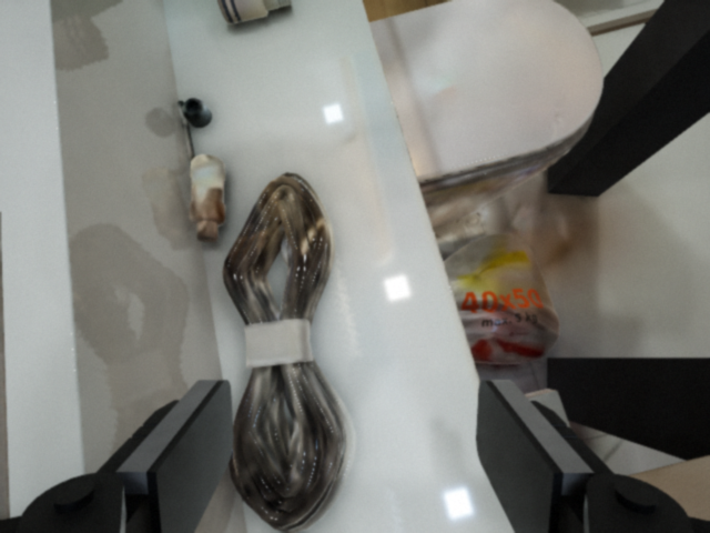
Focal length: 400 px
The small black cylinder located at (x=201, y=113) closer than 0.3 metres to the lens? Yes
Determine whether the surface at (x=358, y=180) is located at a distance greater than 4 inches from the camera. Yes
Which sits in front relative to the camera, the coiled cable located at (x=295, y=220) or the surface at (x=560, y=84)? The coiled cable located at (x=295, y=220)
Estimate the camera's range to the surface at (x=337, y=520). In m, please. ~0.191 metres
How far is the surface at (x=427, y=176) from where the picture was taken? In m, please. ~0.728 metres
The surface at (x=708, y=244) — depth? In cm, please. ~109.3 centimetres
